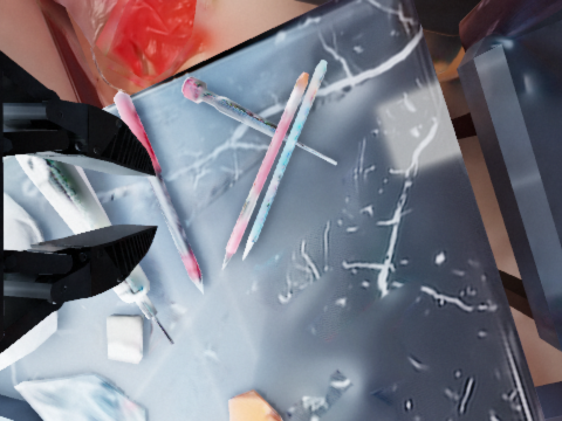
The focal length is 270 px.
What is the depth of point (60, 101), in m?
0.099
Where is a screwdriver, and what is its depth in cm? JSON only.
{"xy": [228, 108], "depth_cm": 19.7}
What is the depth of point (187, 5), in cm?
68.0
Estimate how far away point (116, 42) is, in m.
0.723
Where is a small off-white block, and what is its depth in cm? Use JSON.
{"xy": [128, 344], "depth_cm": 23.5}
